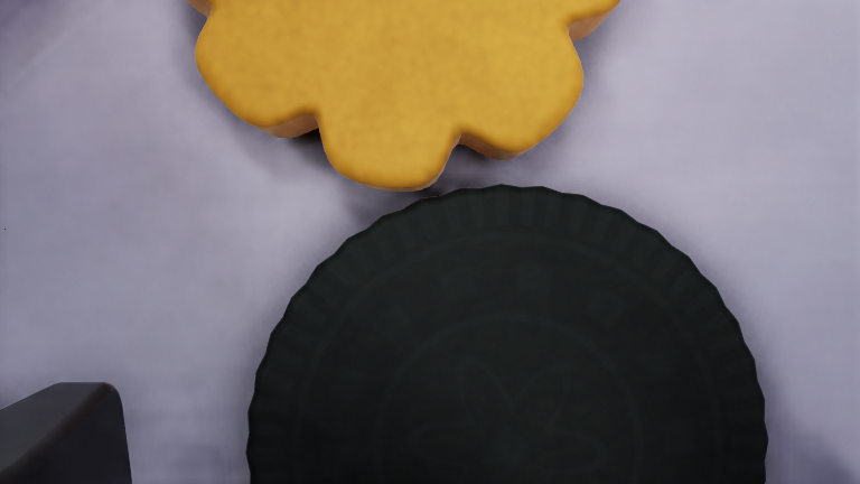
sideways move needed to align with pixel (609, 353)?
0.4 inches to the right

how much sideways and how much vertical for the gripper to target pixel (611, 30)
0.5 inches to the right and 1.0 inches up

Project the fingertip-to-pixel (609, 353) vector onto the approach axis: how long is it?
0.5 inches

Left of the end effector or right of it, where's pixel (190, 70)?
left

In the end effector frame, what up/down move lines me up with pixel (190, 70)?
0.9 inches up

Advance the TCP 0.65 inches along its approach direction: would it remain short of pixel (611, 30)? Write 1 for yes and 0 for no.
1

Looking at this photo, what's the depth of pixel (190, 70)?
3.7 inches

